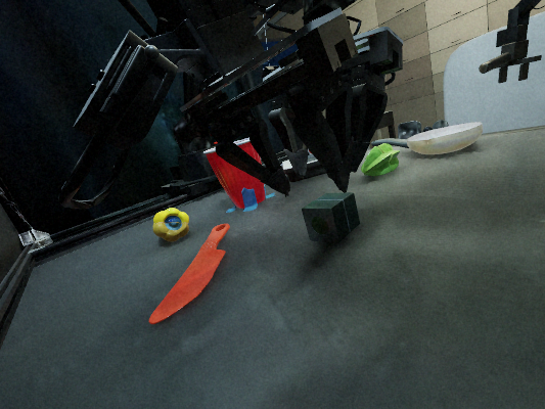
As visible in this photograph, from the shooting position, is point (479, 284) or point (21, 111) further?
point (21, 111)

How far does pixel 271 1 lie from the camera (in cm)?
32.5

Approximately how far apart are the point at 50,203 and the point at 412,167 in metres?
0.857

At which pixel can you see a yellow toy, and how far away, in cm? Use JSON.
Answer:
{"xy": [178, 215], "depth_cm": 40.9}

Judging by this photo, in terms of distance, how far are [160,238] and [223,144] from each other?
0.284m

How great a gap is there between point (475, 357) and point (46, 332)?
336 millimetres

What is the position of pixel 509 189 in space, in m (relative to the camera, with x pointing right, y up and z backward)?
(0.238, 0.015, -0.247)

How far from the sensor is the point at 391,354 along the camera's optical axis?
0.413 feet

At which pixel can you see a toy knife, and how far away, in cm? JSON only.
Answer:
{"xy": [189, 290], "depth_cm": 24.3}

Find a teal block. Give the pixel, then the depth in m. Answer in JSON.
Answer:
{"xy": [348, 205], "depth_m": 0.256}

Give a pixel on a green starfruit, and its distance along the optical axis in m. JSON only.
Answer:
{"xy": [370, 165], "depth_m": 0.415}

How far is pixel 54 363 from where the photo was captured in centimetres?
20.7

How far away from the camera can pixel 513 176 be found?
27.2 cm

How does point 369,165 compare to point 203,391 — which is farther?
point 369,165

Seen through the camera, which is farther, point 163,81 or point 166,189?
point 166,189

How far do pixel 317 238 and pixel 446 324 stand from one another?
14.2 cm

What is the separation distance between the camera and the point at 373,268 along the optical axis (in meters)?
0.195

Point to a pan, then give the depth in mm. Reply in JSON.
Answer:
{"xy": [425, 141], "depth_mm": 427}

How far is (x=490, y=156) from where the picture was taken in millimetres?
354

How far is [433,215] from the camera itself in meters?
0.245

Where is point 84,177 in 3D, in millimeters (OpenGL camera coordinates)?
(-78, 11, -115)

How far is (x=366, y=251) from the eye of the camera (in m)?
0.221
